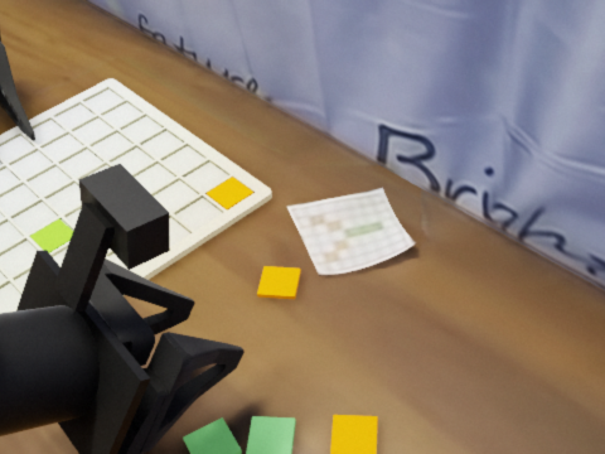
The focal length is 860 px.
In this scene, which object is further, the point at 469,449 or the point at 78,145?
the point at 78,145

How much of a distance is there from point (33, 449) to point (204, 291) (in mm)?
150

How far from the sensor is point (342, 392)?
20.35 inches

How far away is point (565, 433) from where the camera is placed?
48.6 cm

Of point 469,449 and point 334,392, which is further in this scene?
point 334,392

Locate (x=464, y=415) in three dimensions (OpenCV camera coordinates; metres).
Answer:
(0.094, 0.109, 0.499)

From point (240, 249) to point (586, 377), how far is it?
0.808 ft

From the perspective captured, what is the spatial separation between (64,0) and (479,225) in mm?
525

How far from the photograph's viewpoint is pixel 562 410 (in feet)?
1.630

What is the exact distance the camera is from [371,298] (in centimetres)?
56.9

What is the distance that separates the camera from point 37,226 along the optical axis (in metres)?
0.641

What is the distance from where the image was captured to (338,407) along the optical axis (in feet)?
1.672

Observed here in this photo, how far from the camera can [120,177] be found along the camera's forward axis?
399 mm

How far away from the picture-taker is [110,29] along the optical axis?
843mm

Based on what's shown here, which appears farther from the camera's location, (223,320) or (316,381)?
(223,320)

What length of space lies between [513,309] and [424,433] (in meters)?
0.110

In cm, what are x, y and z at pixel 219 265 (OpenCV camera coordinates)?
(-5.8, 2.7, 60.1)
